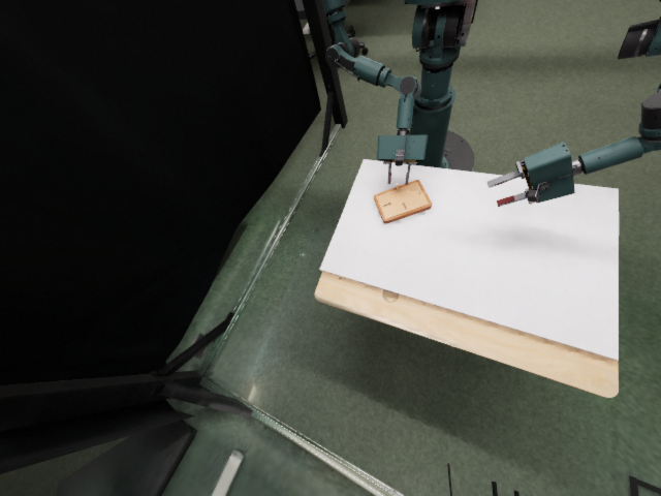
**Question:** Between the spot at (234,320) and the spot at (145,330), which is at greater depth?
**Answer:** It would be the spot at (234,320).

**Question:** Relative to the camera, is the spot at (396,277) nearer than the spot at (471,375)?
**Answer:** yes

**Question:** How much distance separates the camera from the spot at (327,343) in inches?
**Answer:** Looks like 52.1 inches.

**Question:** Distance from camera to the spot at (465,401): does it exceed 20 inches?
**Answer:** yes

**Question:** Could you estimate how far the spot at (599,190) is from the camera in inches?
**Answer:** The spot at (599,190) sits about 29.0 inches away.

